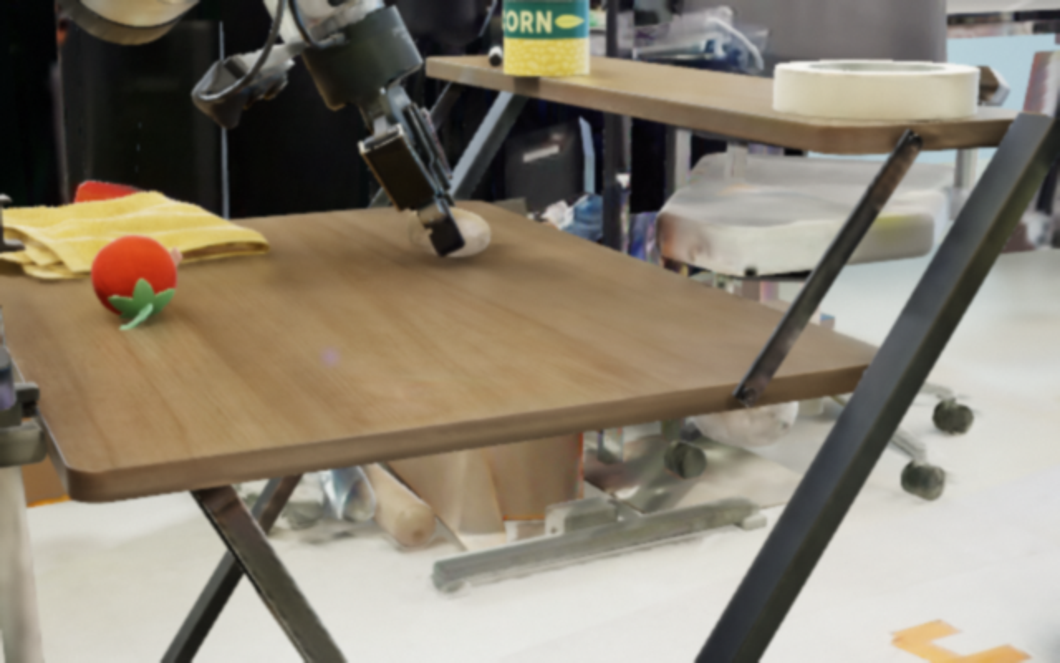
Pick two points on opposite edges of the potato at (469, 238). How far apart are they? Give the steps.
Actual size ≈ 3.1 cm
Edges: (469, 212), (469, 254)
Apparent size = 254 - 212 = 42 px
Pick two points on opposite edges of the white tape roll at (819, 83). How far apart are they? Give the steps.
Actual size ≈ 11.1 cm
Edges: (773, 91), (978, 91)
Apparent size = 978 - 773 = 205 px
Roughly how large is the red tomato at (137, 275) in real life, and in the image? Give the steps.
Actual size ≈ 5.8 cm
Edges: (99, 301), (176, 249)
Apparent size = √((176 - 99)² + (301 - 249)²) = 93 px
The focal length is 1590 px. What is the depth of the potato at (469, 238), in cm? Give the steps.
Distance = focal length · actual size / apparent size = 1590 · 3.1 / 42 = 117.4 cm
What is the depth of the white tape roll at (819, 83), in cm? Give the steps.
Distance = focal length · actual size / apparent size = 1590 · 11.1 / 205 = 86.1 cm
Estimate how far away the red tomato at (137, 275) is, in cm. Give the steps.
Distance = focal length · actual size / apparent size = 1590 · 5.8 / 93 = 99.2 cm
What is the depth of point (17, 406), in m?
0.776
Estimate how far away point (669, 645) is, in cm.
215.1
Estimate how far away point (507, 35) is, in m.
1.164
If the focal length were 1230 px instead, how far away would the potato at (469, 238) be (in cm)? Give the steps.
Distance = focal length · actual size / apparent size = 1230 · 3.1 / 42 = 90.8 cm
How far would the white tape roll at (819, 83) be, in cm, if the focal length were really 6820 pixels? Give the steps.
Distance = focal length · actual size / apparent size = 6820 · 11.1 / 205 = 369.3 cm
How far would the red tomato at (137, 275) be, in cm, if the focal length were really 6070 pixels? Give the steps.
Distance = focal length · actual size / apparent size = 6070 · 5.8 / 93 = 378.6 cm
